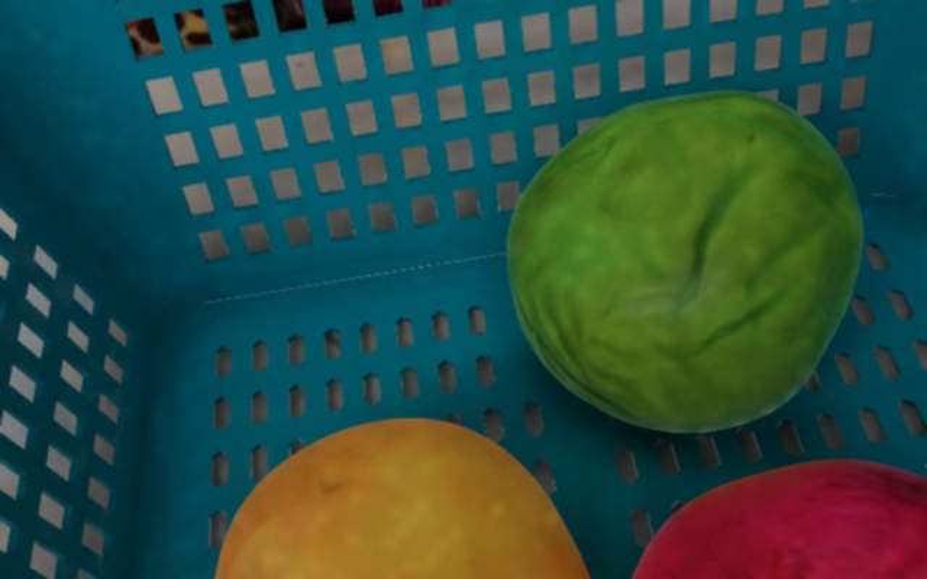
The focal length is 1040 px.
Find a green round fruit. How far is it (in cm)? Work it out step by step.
Location: (723, 293)
Edges: (511, 289), (863, 239)
Size in pixels = sqrt((863 - 511)^2 + (289 - 239)^2) = 356 px
True size ≈ 6.8 cm
Distance from the camera = focal length * true size / size in pixels = 1040 * 6.8 / 356 = 19.9 cm
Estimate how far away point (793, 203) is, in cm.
18.8
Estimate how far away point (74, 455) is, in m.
0.209
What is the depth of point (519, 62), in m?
0.234
